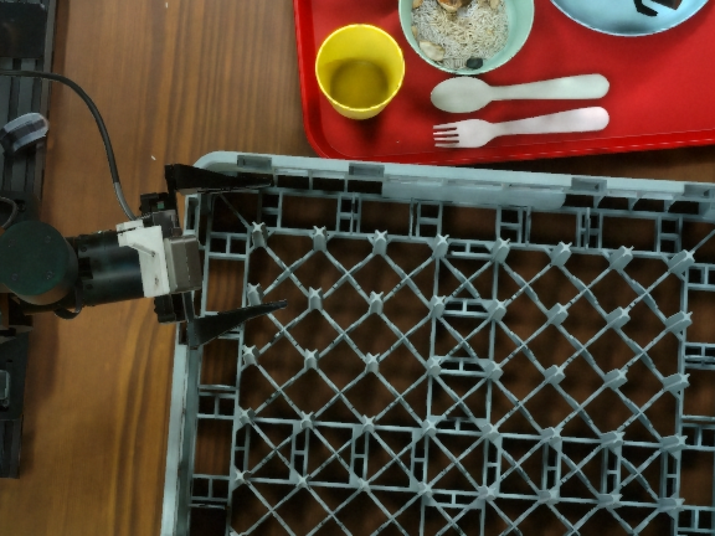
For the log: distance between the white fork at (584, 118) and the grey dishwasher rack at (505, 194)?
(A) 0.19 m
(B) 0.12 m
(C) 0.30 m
B
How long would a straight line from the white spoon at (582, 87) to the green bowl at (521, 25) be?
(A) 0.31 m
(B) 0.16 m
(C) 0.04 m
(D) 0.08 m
D
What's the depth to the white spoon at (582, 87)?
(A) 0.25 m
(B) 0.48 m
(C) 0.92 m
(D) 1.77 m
D
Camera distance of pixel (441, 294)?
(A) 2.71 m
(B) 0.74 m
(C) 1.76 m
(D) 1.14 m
C
